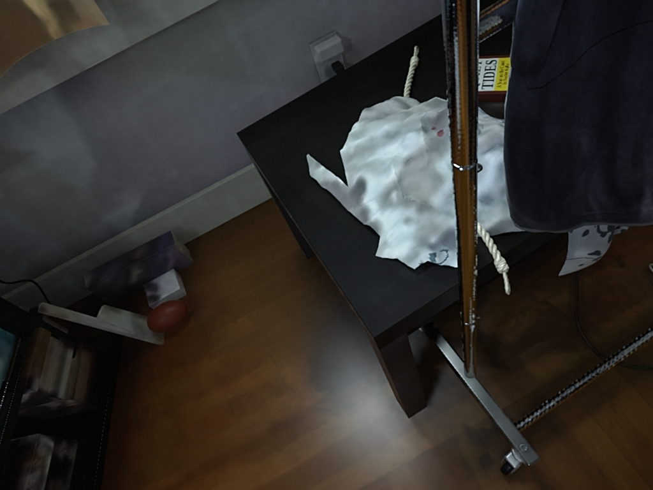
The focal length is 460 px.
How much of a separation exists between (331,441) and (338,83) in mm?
779

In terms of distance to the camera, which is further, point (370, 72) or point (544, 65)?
point (370, 72)

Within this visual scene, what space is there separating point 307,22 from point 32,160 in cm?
73.5

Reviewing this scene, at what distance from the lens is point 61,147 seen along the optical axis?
1099 mm

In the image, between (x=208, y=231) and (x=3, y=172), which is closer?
(x=3, y=172)

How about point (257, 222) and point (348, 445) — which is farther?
point (257, 222)

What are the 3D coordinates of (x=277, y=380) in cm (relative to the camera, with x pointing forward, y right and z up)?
(113.9, -12.2, -33.4)

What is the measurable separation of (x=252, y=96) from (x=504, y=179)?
75.7 cm

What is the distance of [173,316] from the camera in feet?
4.09

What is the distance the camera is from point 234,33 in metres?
1.08

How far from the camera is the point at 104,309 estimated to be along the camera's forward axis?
1.17 meters

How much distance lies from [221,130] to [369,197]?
0.65 metres

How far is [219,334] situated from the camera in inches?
49.36

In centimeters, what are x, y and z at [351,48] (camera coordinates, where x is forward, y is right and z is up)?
(123.2, 6.5, 52.3)

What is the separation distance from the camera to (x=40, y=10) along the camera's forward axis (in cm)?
80.3

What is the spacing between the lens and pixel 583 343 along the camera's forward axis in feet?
3.30

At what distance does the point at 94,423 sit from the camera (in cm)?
117.2
